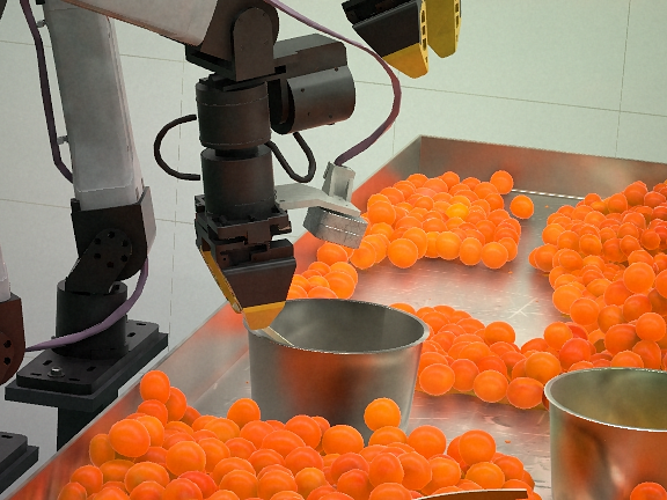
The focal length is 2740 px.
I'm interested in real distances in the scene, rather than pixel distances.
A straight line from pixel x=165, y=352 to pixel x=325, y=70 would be 199 centimeters long.
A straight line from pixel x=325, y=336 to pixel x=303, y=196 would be 20 centimeters long.
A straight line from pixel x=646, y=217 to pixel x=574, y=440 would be 84 centimeters long.
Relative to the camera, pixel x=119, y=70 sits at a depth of 237 centimeters.
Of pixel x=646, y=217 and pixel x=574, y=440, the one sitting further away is pixel x=646, y=217.
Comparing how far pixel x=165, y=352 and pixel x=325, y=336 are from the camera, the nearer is pixel x=325, y=336.
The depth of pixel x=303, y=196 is 220 centimeters.
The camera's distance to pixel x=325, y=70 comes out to 220 centimeters.
